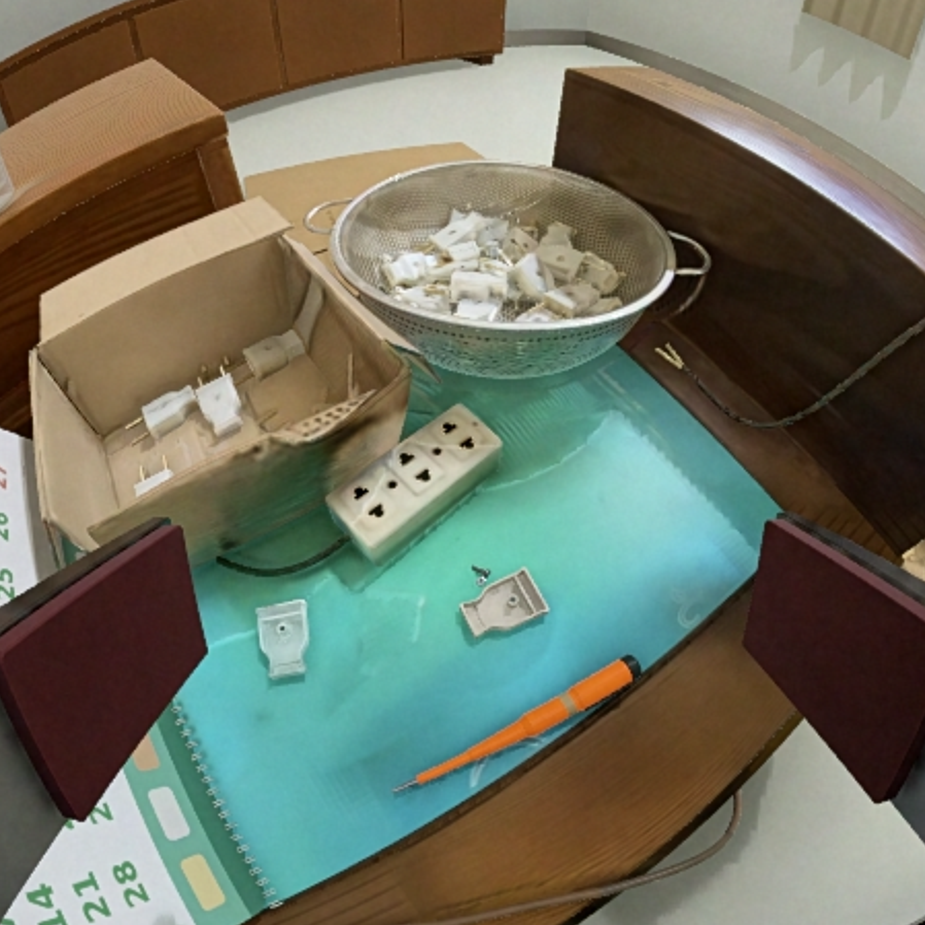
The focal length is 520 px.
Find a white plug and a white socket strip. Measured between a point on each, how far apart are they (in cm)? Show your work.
White plug: pixel (225, 402), depth ≈ 32.6 cm
White socket strip: pixel (466, 446), depth ≈ 30.3 cm
Difference in the image plane ≈ 17.3 cm
Depth difference = 32.6 - 30.3 = 2.3 cm
Total distance = √(difference in the image plane² + depth difference²) = √(17.3² + 2.3²) = 17.5 cm
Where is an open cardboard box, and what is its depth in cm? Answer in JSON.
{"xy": [268, 466], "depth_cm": 22.8}
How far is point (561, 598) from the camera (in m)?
0.28
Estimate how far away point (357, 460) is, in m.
0.27
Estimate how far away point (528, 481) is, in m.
0.32
